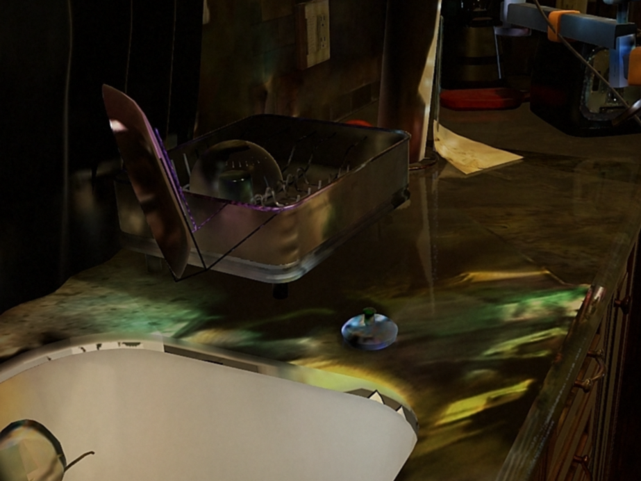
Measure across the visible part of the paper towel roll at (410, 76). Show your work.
Actual span ≈ 8.6 cm
Opposite edges: (381, 74), (433, 78)
Apparent span = √((433 − 381)² + (78 − 74)²) = 52 px
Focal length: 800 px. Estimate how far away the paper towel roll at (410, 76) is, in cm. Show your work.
Depth = focal length × actual span ÷ apparent span = 800 × 8.6 ÷ 52 = 132.3 cm
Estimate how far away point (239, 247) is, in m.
0.88
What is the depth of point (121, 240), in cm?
96.7
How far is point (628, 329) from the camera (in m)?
1.47
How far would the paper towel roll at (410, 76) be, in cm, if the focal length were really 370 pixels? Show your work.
Depth = focal length × actual span ÷ apparent span = 370 × 8.6 ÷ 52 = 61.2 cm
